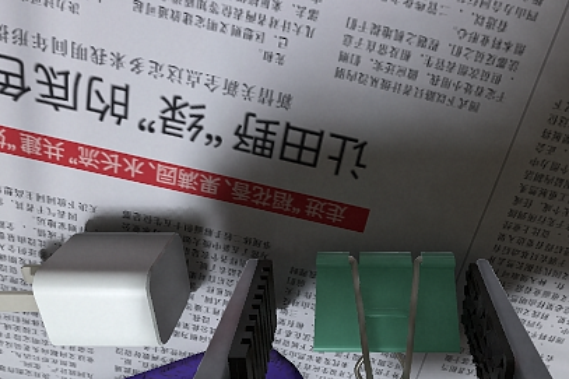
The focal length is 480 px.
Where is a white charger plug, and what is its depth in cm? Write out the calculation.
Location: (77, 305)
Edges: (92, 232), (92, 345)
Span in the image = 345 - 232 = 113 px
True span ≈ 3.1 cm
Depth = focal length × true span / span in the image = 480 × 3.1 / 113 = 13.2 cm
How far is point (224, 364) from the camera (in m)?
0.105
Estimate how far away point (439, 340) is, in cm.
13.4
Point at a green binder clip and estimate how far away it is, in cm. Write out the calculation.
Location: (411, 320)
Edges: (314, 328), (458, 328)
Span in the image = 458 - 314 = 144 px
True span ≈ 4.0 cm
Depth = focal length × true span / span in the image = 480 × 4.0 / 144 = 13.3 cm
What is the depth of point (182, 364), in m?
0.162
